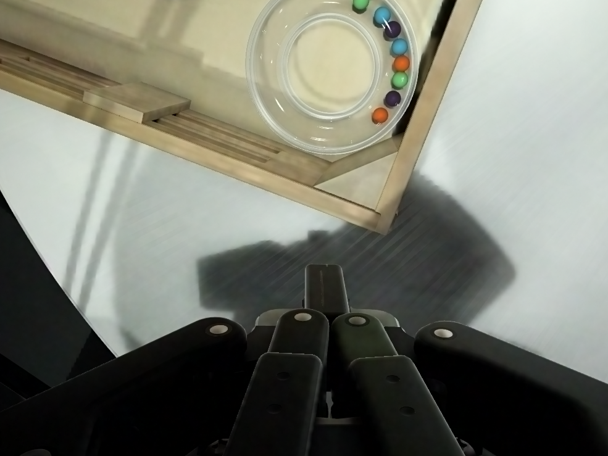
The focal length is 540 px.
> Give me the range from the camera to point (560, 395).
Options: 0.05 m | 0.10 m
0.10 m
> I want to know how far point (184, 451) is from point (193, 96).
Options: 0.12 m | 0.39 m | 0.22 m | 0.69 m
0.22 m
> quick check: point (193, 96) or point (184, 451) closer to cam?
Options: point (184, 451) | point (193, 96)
point (184, 451)
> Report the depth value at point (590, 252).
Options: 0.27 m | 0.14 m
0.27 m
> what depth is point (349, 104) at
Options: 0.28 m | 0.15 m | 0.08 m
0.28 m
